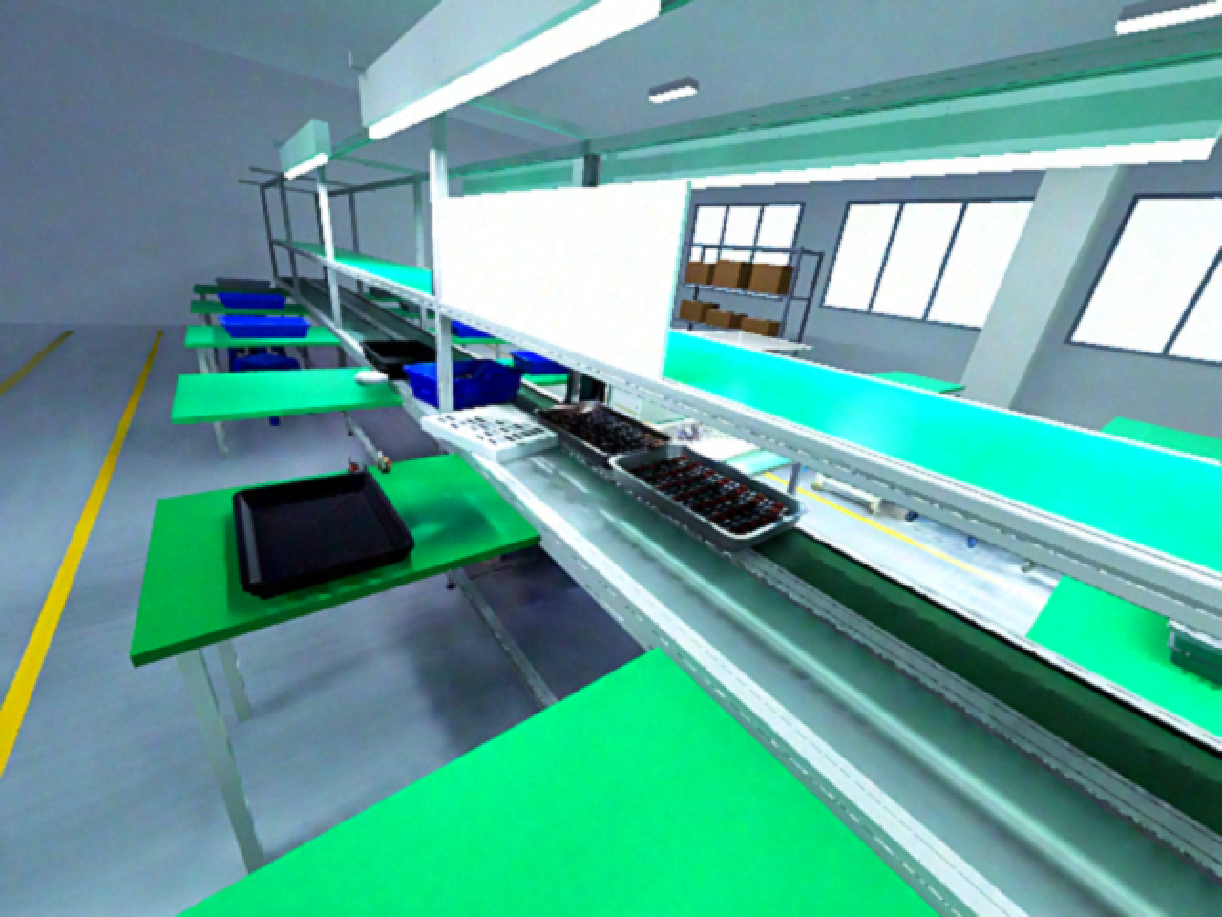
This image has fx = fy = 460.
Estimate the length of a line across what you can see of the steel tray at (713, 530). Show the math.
Real size ≈ 50.9 cm
Opposite edges: (620, 454), (778, 533)
Size in the image = √((778 − 620)² + (533 − 454)²) = 177 px
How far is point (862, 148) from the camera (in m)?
1.095
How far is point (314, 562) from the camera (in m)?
0.966
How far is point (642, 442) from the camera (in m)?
1.648
